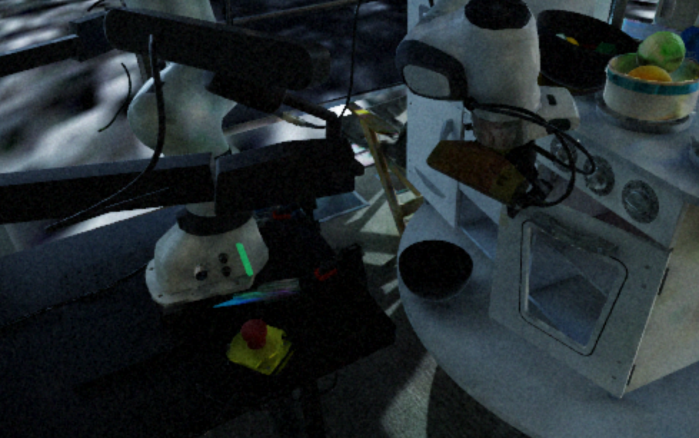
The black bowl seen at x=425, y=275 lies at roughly 118.8 centimetres from the camera.
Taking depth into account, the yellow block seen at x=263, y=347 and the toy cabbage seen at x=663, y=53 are 71.3 centimetres apart.
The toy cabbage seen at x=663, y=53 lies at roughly 70.2 centimetres from the camera.
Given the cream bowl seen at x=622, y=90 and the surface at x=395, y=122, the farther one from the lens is the surface at x=395, y=122.
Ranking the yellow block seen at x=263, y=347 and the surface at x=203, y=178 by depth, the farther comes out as the yellow block seen at x=263, y=347.
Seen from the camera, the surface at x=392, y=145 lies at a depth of 227.4 centimetres.
